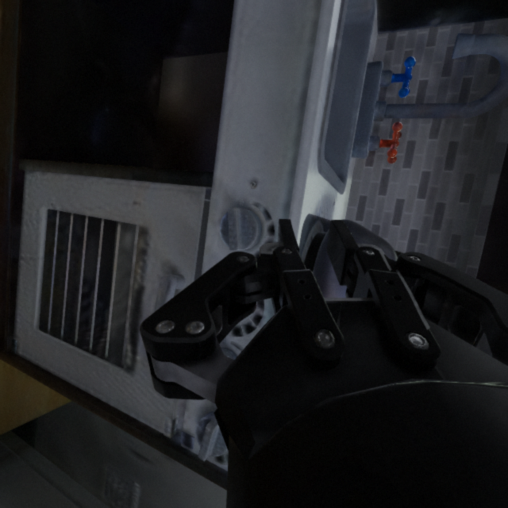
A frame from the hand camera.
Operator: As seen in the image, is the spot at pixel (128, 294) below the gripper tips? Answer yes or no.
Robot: Yes.
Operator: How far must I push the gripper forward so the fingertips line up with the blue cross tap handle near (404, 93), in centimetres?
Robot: 28.7 cm.
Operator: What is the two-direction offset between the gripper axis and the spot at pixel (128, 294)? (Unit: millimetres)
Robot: Left: 190 mm, down: 147 mm.
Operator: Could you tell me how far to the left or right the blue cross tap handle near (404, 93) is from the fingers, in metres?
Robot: Right: 0.167 m.
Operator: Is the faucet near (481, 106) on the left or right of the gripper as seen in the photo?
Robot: Right.
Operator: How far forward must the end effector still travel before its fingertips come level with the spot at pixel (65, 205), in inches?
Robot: 8.6 in.
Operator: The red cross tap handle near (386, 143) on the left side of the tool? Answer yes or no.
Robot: No.
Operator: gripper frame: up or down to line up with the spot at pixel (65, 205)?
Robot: Down.
